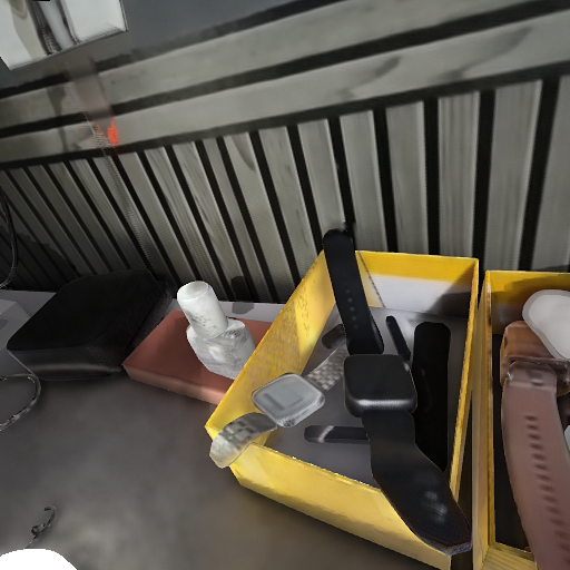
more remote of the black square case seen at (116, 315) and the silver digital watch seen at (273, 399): the black square case
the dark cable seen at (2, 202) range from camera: 22 cm
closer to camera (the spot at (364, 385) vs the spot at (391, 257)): the spot at (364, 385)
